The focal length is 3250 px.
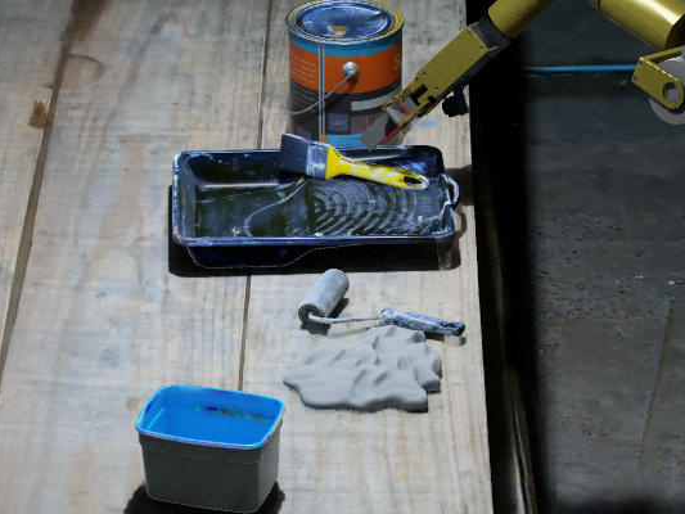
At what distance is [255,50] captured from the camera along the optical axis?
4533mm

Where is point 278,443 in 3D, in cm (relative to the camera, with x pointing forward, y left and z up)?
(348.9, 6.9, -20.0)

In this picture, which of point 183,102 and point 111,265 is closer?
point 111,265

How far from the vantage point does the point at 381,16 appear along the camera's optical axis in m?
4.217

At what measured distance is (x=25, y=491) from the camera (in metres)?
3.504

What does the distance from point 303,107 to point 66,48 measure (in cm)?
49.4

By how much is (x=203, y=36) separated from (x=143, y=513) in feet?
4.130

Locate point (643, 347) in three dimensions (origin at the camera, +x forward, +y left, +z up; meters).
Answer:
(5.164, -0.477, -0.144)

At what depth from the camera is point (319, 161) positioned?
13.465ft

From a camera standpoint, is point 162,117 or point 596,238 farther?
point 596,238

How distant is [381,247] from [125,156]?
0.420m

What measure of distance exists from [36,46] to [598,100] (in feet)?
5.423

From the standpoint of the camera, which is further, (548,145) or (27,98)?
(548,145)

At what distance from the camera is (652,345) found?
5171 mm

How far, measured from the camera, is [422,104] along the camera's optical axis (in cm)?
399.6

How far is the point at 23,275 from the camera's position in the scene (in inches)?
155.34

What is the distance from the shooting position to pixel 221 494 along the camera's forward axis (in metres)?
3.446
